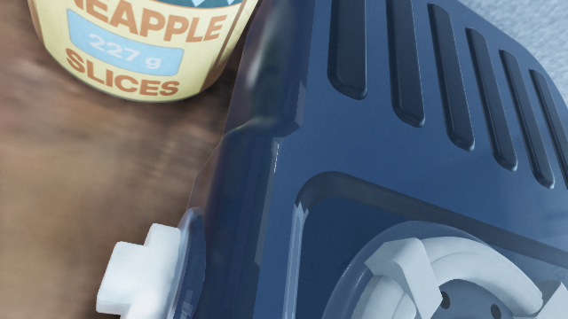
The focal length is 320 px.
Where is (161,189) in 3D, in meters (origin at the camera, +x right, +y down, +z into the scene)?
(-0.037, 0.009, 0.097)

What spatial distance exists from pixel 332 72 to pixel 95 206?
7.5 centimetres

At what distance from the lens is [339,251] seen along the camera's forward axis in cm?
7.1

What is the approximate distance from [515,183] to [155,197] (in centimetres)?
12.1

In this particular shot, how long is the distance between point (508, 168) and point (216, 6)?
0.364 ft

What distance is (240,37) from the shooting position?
13.6 cm

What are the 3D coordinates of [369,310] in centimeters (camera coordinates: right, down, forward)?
(1.7, 2.9, 6.2)

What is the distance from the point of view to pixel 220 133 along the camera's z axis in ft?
0.37

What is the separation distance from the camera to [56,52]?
0.09 m

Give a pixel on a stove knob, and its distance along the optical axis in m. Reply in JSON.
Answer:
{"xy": [131, 283], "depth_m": 0.059}

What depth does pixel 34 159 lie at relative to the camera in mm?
85

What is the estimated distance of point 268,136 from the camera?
0.235ft

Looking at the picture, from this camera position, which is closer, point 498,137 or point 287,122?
point 287,122

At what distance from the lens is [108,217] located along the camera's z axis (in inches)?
3.46

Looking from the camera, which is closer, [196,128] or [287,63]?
[287,63]

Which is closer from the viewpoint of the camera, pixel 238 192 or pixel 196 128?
pixel 238 192

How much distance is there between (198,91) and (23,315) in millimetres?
78

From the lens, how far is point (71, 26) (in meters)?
0.08
